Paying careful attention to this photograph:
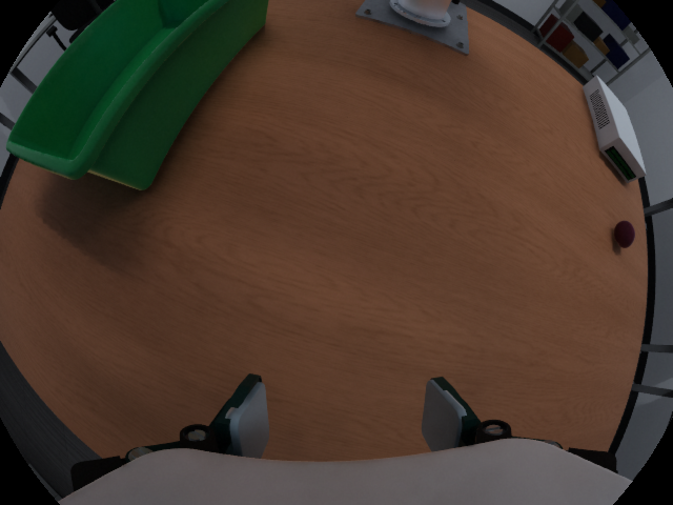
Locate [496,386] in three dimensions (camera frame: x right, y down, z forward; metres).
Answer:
(0.200, 0.167, 0.248)

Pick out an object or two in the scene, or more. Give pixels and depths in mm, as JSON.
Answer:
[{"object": "fruit", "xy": [626, 238], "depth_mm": 271}, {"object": "control box", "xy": [609, 149], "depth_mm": 318}, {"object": "green bin", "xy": [90, 96], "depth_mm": 233}]

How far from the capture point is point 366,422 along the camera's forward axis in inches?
9.16

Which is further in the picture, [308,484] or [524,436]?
[524,436]

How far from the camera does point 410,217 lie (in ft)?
0.890

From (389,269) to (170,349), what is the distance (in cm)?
25.4

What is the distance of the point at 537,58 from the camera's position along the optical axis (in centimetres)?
37.8

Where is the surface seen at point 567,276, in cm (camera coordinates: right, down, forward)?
(35.1, 3.6, 28.1)

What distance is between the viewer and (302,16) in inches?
12.66

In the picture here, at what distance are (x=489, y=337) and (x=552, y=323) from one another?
127 mm

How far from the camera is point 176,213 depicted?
9.92 inches

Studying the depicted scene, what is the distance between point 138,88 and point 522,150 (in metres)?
0.486

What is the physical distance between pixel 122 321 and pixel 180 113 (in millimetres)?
261

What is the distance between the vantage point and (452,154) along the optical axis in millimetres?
291

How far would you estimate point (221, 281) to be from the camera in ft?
0.804

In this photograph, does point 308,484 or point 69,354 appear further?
point 69,354

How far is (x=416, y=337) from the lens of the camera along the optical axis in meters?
0.251

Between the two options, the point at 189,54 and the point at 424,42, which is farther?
the point at 424,42
